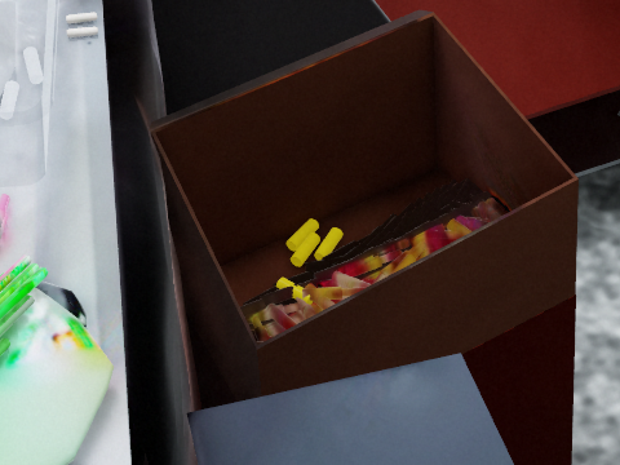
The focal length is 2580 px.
In this photo, of the spot at x=508, y=91 and the spot at x=314, y=420, the more distant one is the spot at x=508, y=91.
From where the picture was taken, the spot at x=461, y=133 is about 10 ft away.
The depth of the spot at x=426, y=116 is 10 ft.
Measured from the camera, the spot at x=481, y=415 is 8 ft away.
Along the camera's viewing axis, the spot at x=519, y=322 is 9 ft out.
The z-distance from the camera to the spot at x=258, y=84 is 9 ft.
